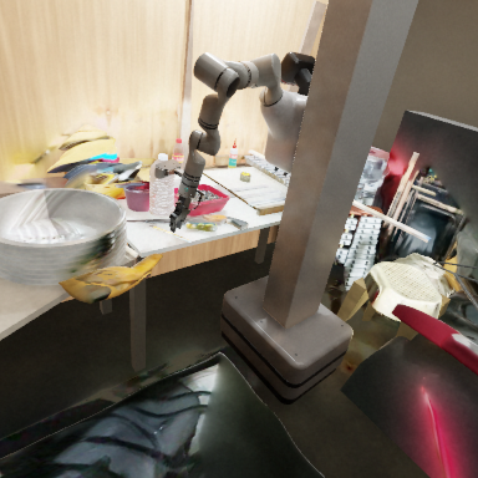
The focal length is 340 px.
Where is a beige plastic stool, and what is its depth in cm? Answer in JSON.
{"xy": [395, 281], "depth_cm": 155.5}
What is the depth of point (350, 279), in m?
2.254
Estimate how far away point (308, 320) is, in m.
1.529
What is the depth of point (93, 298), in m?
0.856
